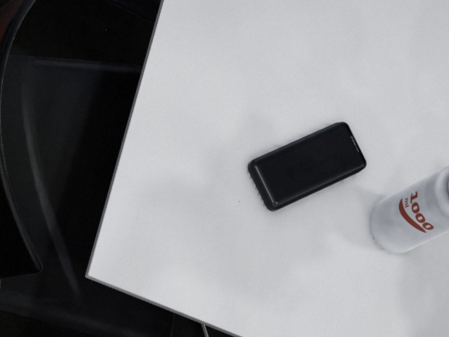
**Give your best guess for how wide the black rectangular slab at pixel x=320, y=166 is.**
~0.3 ft.

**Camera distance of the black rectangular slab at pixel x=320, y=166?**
~11.0 ft.

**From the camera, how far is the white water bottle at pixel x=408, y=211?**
~10.8 ft.

